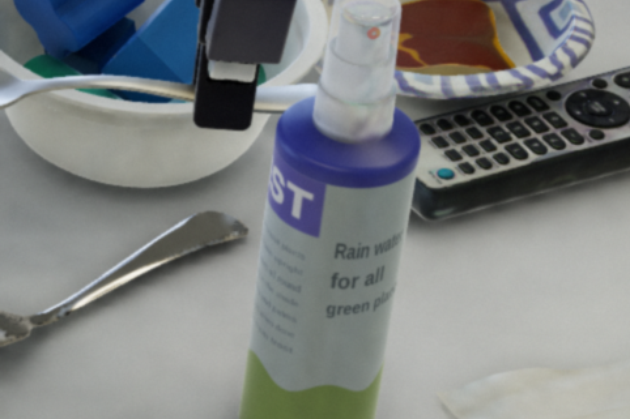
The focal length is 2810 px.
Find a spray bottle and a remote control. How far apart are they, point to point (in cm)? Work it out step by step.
Spray bottle: at (362, 216), depth ≈ 97.3 cm
Remote control: at (554, 137), depth ≈ 120.9 cm
Offset in the image plane ≈ 8.4 cm
Depth offset = 120.9 - 97.3 = 23.6 cm
Total distance = sqrt(offset in the image plane^2 + depth offset^2) = sqrt(8.4^2 + 23.6^2) = 25.1 cm
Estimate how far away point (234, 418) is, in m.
1.061
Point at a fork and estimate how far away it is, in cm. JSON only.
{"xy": [224, 227], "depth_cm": 115.0}
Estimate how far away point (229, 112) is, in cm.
106.0
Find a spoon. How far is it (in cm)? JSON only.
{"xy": [16, 93], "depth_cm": 105.8}
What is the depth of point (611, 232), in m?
1.196
